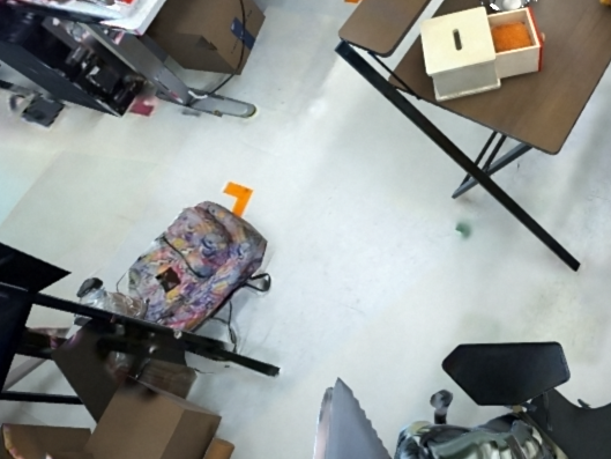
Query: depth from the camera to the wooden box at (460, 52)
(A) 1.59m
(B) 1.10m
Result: (B)
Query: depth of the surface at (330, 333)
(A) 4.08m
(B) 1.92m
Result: (B)
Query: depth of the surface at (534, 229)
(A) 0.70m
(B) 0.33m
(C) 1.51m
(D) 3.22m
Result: (C)
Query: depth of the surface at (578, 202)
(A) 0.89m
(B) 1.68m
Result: (B)
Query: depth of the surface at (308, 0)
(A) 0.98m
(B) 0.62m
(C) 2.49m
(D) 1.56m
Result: (C)
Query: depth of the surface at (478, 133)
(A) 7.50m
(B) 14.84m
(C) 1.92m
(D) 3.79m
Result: (C)
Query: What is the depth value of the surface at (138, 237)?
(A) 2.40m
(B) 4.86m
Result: (A)
